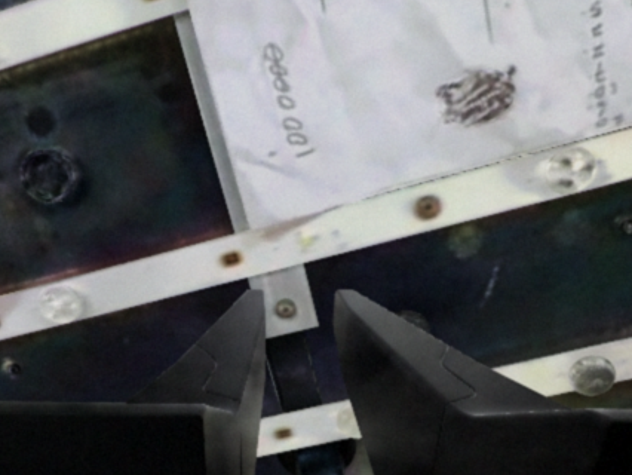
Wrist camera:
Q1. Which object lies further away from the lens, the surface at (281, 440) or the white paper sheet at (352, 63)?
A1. surface at (281, 440)

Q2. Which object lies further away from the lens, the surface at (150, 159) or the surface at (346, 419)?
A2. surface at (346, 419)

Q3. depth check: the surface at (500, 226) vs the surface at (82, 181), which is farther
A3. surface at (500, 226)

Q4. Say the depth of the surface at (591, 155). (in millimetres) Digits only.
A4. 163

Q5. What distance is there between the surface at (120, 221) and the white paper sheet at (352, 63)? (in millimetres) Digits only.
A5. 96

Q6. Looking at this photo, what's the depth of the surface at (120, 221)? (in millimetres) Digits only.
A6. 151

